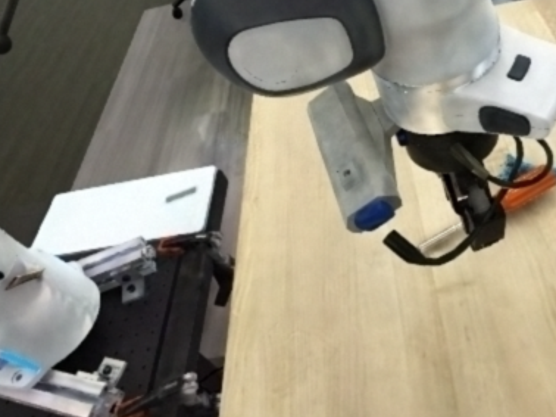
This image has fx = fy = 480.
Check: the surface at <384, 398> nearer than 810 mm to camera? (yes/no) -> Yes.
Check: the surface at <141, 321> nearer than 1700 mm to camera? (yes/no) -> Yes.
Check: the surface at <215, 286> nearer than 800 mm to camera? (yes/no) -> No.
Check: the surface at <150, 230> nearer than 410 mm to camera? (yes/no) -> No.
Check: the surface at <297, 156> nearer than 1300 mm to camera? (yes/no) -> Yes.
